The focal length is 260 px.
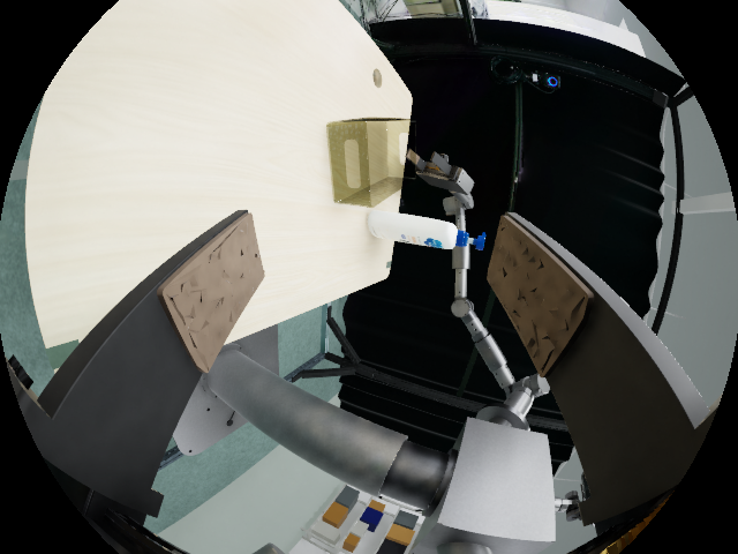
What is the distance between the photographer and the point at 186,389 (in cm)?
4.4

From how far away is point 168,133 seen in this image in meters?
0.167

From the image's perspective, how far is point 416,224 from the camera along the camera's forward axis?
538 mm

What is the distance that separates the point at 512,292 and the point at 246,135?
316 mm

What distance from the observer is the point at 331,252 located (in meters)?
0.485

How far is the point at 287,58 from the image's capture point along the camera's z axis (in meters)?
0.254

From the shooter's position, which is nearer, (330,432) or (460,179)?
(330,432)

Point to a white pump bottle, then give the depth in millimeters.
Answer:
[420,233], 539 millimeters

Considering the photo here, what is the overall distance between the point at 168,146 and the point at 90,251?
0.123 m

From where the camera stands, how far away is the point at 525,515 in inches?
9.25

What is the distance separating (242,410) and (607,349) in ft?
2.260

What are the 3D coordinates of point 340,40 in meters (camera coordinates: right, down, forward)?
(-0.051, -0.428, 0.326)

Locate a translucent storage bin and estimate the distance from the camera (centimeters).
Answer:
[353,176], 48.1 centimeters

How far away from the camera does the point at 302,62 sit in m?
0.280

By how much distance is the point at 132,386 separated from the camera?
0.028 m

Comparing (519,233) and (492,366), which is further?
(492,366)

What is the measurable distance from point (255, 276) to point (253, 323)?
295mm

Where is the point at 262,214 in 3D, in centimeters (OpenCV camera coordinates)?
(-14.0, -8.3, 31.2)

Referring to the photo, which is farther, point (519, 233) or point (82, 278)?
point (82, 278)
